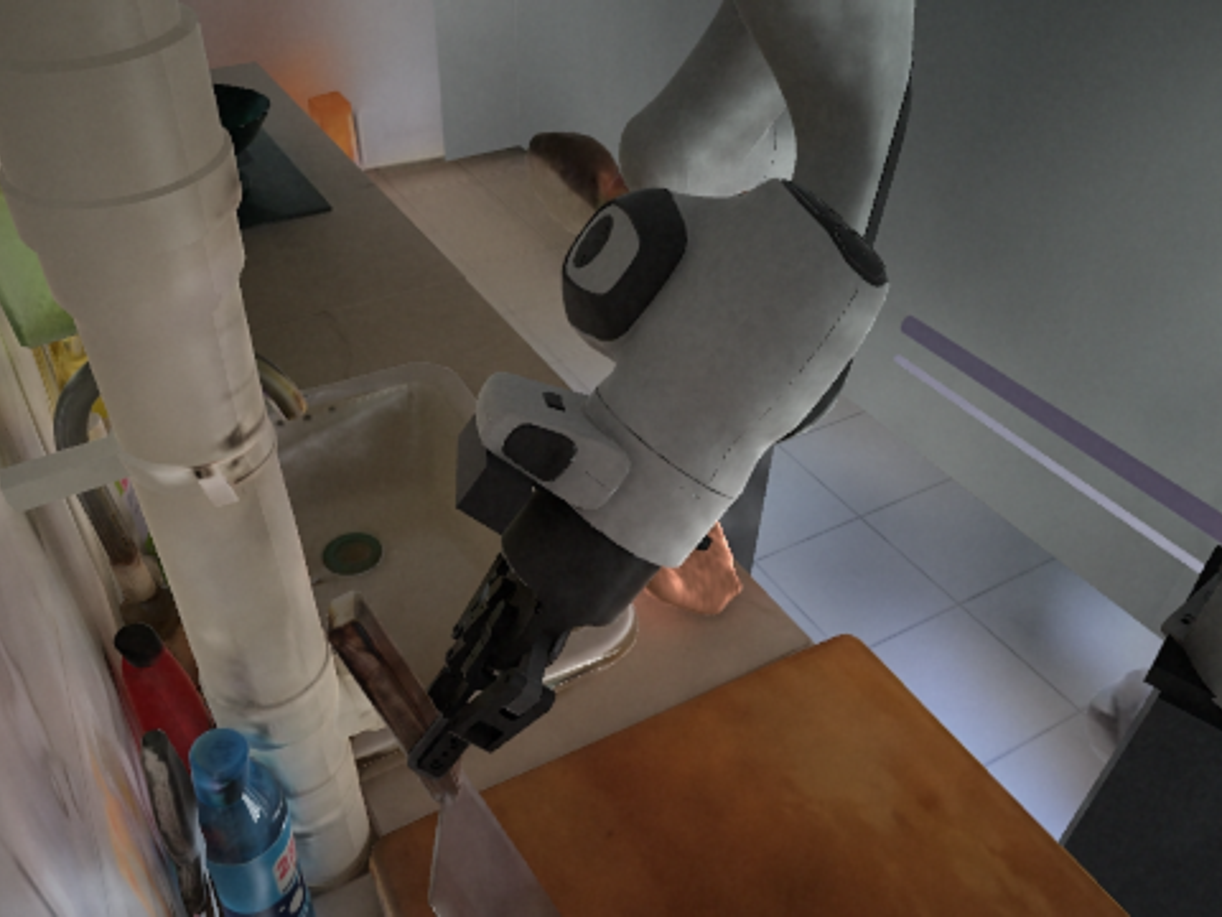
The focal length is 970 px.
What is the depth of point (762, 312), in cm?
42.0
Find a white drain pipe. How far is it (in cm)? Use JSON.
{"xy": [90, 92], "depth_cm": 34.8}
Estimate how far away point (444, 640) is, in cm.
104.9
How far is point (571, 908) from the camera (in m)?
0.701
